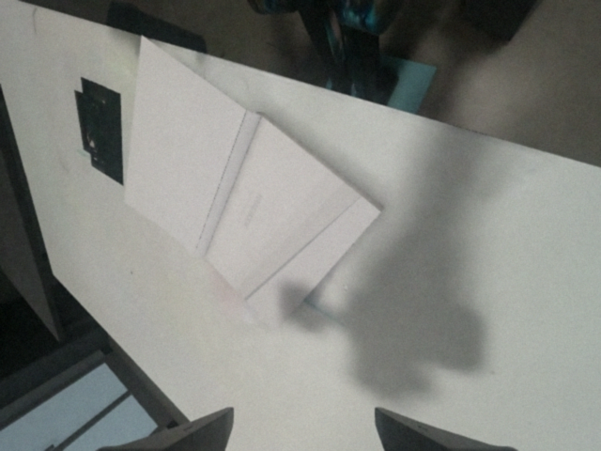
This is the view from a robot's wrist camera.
How far away does the point at column 220, row 198 sit from the point where this was shot, in inches? Round it. Estimated at 11 inches.
Work out how far the point at column 202, row 152 is from the camera's viewpoint. Answer in inches. Round it. I'd estimate 10 inches.
How far is the white book @ column 255, row 240 located from the point at column 346, row 197, in inches? Round it. Best guess: 5 inches.
I'd like to know the distance between the point at column 14, row 101 and the point at column 220, row 198. Answer in inches. Round it. I get 27 inches.
Which is closer to where the photo was taken from, the white book @ column 255, row 240 or the point at column 346, row 197? That's the point at column 346, row 197.
